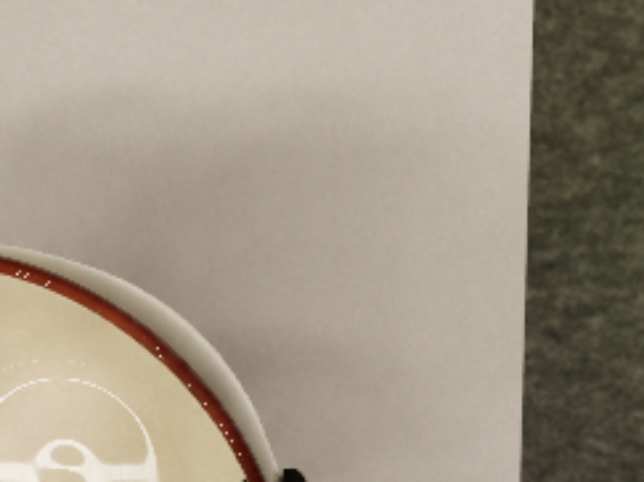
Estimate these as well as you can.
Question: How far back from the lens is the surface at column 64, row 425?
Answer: about 13.4 cm

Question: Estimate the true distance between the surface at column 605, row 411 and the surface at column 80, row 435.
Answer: about 82.0 cm

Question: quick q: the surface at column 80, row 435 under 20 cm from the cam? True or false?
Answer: true

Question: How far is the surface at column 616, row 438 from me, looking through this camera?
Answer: about 80.5 cm

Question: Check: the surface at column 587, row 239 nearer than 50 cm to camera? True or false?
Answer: false

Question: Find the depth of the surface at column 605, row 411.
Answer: about 80.5 cm

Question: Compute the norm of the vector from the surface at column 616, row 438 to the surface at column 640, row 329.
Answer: about 14.9 cm

